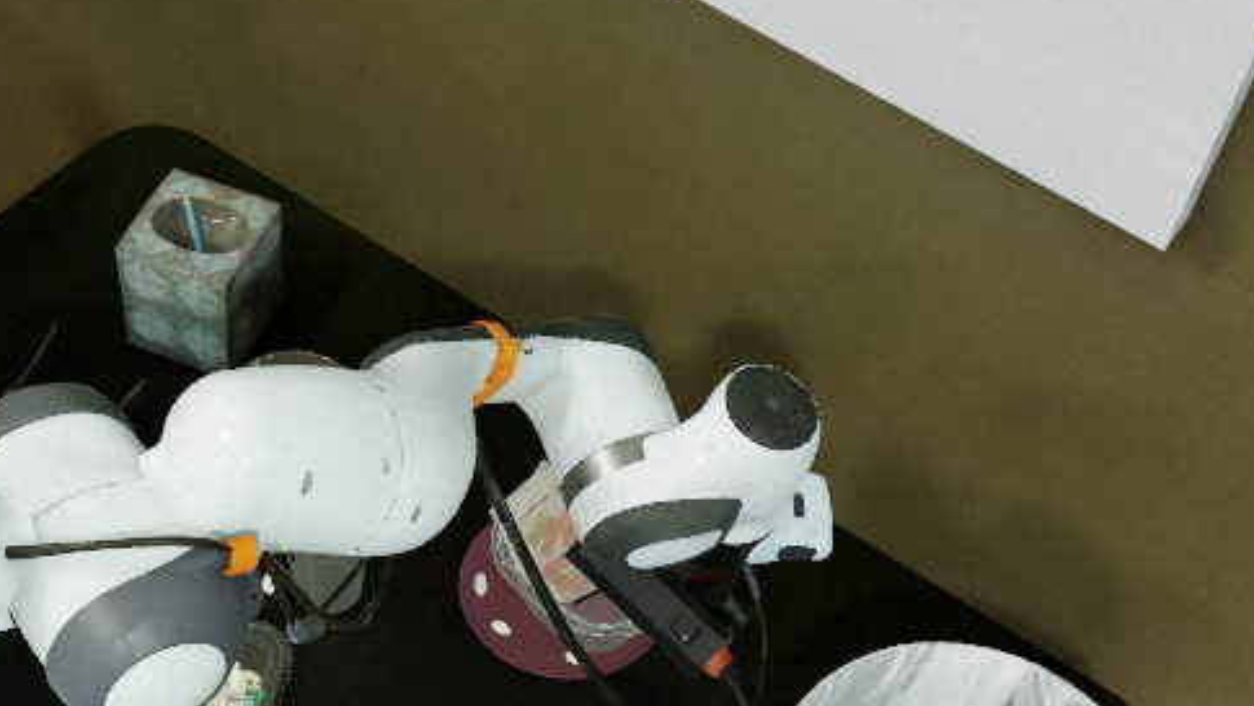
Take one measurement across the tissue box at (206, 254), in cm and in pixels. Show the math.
Real size ≈ 17.0 cm
Edge pixels: (169, 358), (230, 189)
Apparent size = √((230 − 169)² + (358 − 189)²) = 180 px
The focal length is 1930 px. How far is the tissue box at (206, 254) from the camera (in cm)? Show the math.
Distance from the camera = focal length × real size ÷ apparent size = 1930 × 17.0 ÷ 180 = 182.3 cm
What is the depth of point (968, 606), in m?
1.766
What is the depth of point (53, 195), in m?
1.921
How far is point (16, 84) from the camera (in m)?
2.143
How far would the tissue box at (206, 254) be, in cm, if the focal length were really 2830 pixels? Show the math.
Distance from the camera = focal length × real size ÷ apparent size = 2830 × 17.0 ÷ 180 = 267.3 cm
